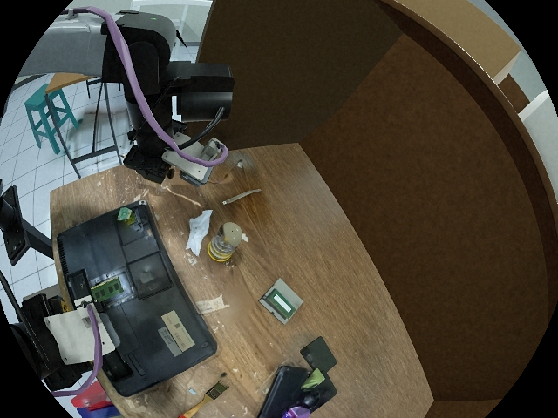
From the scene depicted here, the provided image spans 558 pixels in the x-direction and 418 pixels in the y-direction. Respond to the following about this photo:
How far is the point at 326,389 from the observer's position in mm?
336

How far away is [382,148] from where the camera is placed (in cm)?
45.9

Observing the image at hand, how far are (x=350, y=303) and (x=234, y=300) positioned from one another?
31.1 centimetres

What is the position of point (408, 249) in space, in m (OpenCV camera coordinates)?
(0.359, 0.112, 0.474)

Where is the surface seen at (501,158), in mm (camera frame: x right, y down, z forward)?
(457, -105, 222)

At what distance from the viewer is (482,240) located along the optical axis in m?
0.29

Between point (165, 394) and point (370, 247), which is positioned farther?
point (370, 247)

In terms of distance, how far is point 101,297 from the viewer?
0.776 ft

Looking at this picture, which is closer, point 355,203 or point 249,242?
point 249,242

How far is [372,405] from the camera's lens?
0.35 meters

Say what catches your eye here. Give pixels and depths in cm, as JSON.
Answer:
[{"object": "wooden-top table", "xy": [109, 150], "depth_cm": 90.9}, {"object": "green ram module", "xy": [112, 284], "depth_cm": 25.7}, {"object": "teal stool", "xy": [57, 152], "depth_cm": 81.7}]

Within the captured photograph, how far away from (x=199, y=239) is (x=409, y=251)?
1.760 ft

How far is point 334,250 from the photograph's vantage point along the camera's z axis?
1.779 feet

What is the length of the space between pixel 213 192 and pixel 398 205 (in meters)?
0.47

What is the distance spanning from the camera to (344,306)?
47.3 cm

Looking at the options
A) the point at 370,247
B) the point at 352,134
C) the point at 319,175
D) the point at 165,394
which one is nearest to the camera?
the point at 165,394

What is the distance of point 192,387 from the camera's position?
253 mm

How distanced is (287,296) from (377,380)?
0.41 m
